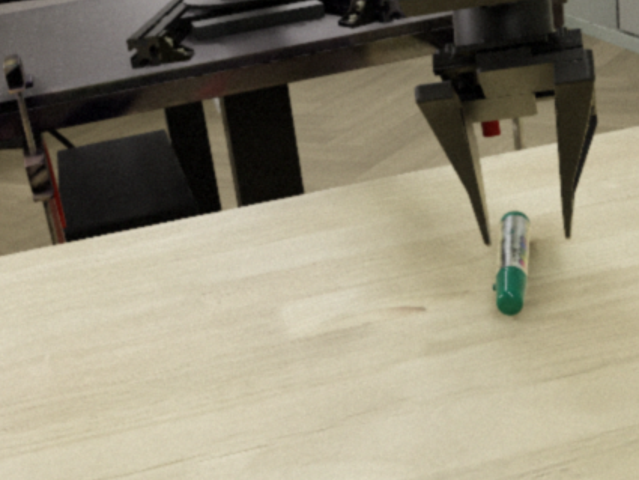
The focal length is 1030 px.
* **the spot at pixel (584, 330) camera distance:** 56.2cm.
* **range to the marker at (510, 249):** 62.6cm.
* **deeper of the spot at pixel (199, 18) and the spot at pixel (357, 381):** The spot at pixel (199, 18).
